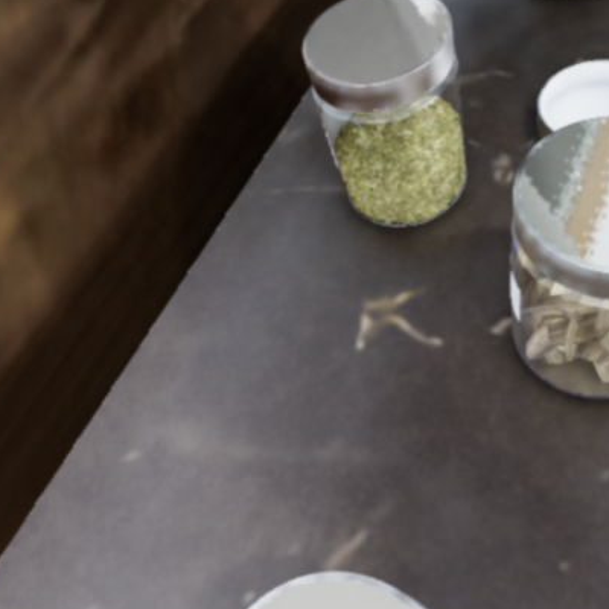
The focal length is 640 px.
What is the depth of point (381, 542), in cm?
29.5
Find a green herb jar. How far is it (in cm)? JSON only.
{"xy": [417, 159], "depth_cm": 34.6}
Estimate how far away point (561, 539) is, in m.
0.280
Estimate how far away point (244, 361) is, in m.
0.365
